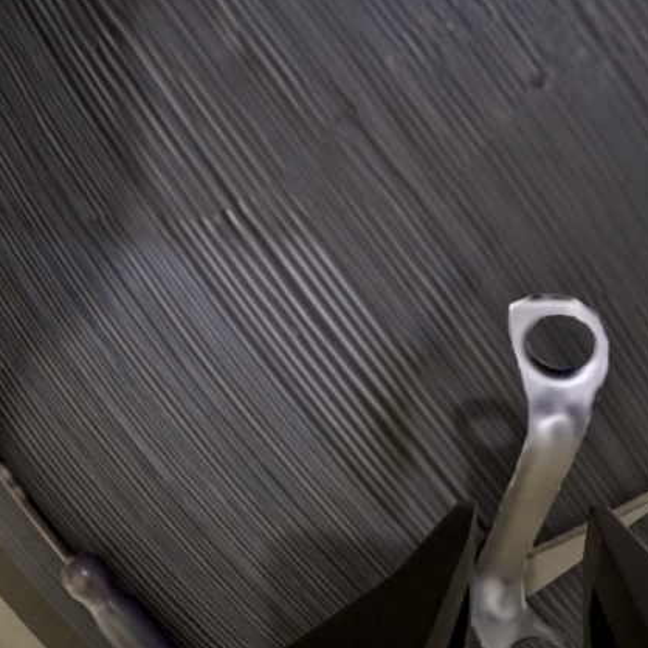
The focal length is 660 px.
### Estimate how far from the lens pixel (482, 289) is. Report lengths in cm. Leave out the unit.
13.8

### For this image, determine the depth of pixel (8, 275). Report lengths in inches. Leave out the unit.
6.9

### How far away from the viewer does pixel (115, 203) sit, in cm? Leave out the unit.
16.0

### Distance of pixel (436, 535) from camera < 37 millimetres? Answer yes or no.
No.

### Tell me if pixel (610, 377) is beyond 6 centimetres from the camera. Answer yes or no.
Yes.

